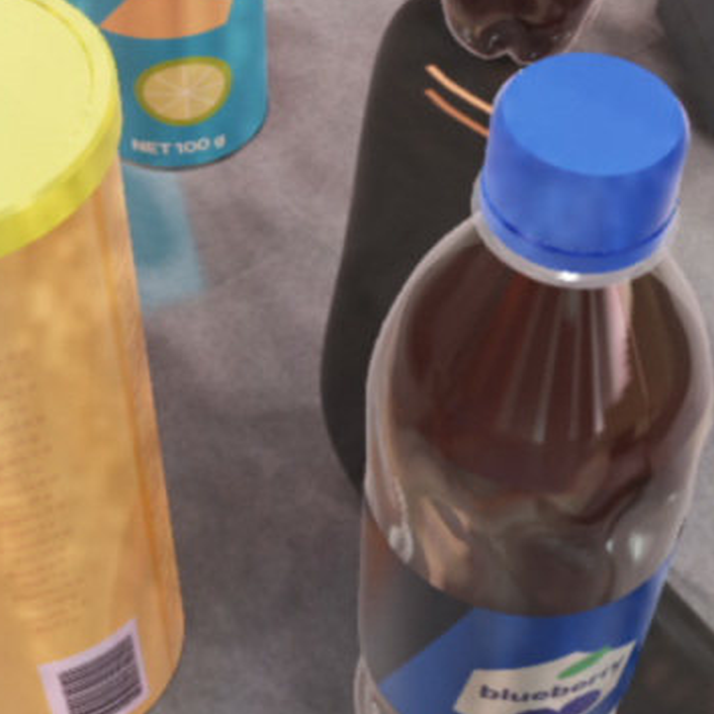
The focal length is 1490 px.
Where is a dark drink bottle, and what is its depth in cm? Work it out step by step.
Location: (502, 433)
Edges: (366, 397), (693, 491)
Apparent size = √((693 − 366)² + (491 − 397)²) = 340 px
Physical size ≈ 6.0 cm
Depth = focal length × physical size / apparent size = 1490 × 6.0 / 340 = 26.3 cm
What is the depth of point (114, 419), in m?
0.302
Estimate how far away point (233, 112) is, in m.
0.518
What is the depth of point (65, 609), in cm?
33.2
